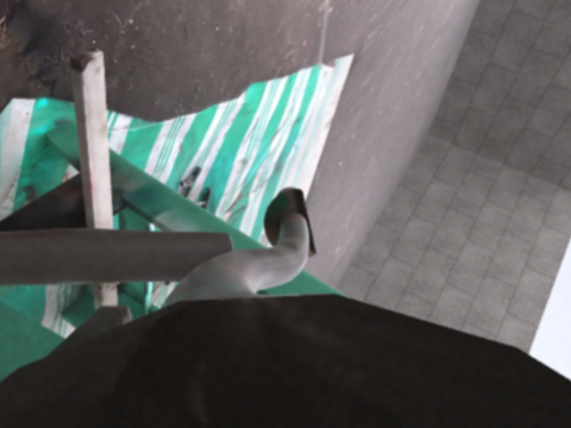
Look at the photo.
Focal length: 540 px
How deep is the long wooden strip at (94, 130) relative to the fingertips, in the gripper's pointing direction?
The gripper's remaining advance to be level with the long wooden strip at (94, 130) is 36.1 centimetres.

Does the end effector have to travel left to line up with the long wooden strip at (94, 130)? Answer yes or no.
Yes.

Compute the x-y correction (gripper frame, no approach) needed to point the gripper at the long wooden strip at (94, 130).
The alignment correction needed for the long wooden strip at (94, 130) in the end effector's frame is 11.5 centimetres to the left and 11.7 centimetres down.

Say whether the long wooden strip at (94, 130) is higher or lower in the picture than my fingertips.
The long wooden strip at (94, 130) is higher in the picture.

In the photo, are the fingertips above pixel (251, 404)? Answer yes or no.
Yes.

